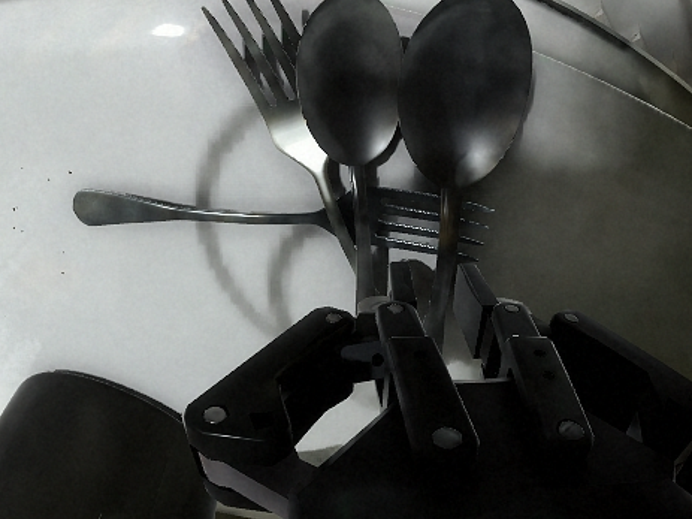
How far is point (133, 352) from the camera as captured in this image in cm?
22.1

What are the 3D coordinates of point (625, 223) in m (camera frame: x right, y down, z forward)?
(0.122, -0.018, 0.158)

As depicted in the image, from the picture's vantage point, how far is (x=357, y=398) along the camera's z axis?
233mm

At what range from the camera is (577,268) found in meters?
0.174

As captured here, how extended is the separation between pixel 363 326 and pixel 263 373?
39mm

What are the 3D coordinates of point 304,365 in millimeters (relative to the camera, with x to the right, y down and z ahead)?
(-10, 26, 103)

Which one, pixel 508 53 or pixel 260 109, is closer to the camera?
pixel 508 53

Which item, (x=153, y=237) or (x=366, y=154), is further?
(x=153, y=237)

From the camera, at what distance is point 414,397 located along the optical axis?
8.1 centimetres

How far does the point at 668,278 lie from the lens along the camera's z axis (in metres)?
0.173

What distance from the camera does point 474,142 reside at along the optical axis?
13.9cm

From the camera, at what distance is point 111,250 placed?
0.180 metres

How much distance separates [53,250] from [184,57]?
0.403ft

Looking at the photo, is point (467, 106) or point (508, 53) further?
point (467, 106)

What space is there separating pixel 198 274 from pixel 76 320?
0.309 ft

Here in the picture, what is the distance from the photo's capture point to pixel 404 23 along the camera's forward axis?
128 mm

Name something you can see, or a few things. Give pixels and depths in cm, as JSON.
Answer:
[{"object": "black pot", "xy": [132, 494], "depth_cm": 19.1}, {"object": "fork", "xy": [88, 204], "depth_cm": 16.1}, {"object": "spoon", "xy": [482, 42], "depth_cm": 11.4}]

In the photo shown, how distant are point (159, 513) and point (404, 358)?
0.656 feet
